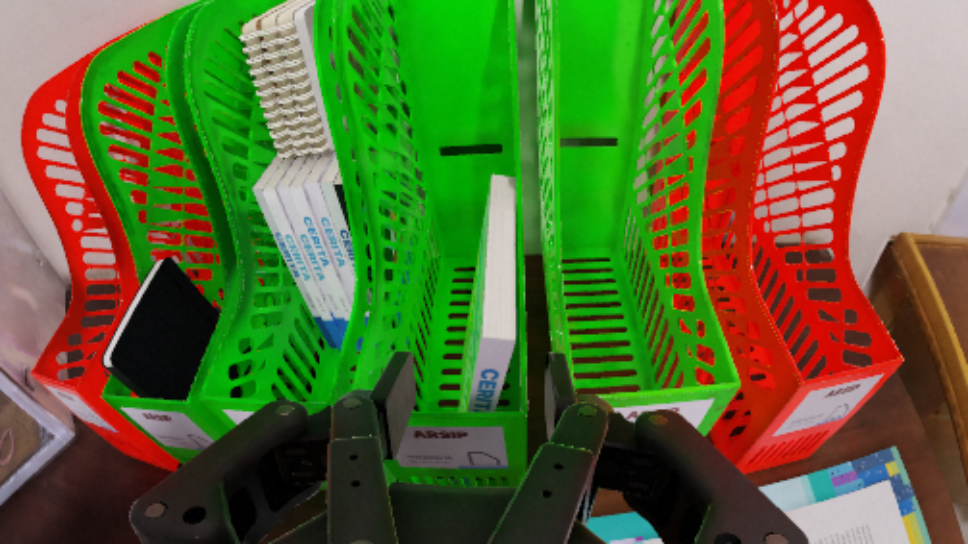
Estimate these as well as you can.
Lateral offset direction of the textbook @ [799, 491] relative to the TCP: left or right?
right
How far must the jaws travel forward to reach the level of the textbook @ [799, 491], in centimeters? Number only.
6.0
Is moving up or moving down in the wrist cam view what aims the gripper at the small spiral notebook @ [256, 54]?
up
How far must the fingertips go to be at the point at [372, 97], in centimeters? Number only.
16.7
I need the distance from the fingertips to the red basket @ [813, 408]. Give it in centimeters. Number only.
19.2
Along the gripper's forward direction, how far do the fingertips have left to the point at [876, 373], in centimeters? Number only.
2.8
How much further along its pointing direction must the tool tip go to reach the level of the green basket @ [460, 91], in centimeters? Number only.
20.4
